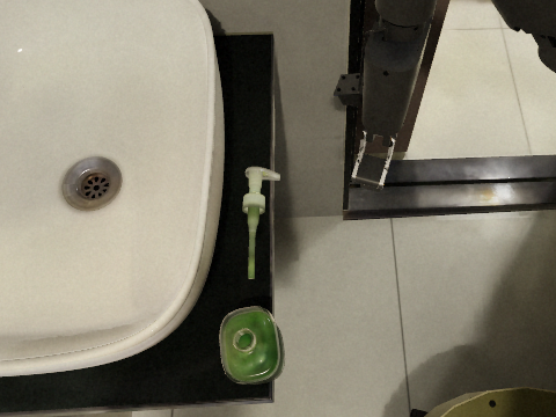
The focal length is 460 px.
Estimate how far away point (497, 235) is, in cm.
136.6
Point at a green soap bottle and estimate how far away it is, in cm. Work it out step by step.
Location: (263, 355)
Endpoints: (246, 306), (257, 384)
Size in the image = sqrt((257 - 246)**2 + (384 - 306)**2) = 79 px
True size ~ 7.3 cm
Distance = focal length * true size / size in the image = 460 * 7.3 / 79 = 42.5 cm
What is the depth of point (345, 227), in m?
1.368
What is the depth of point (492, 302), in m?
1.287
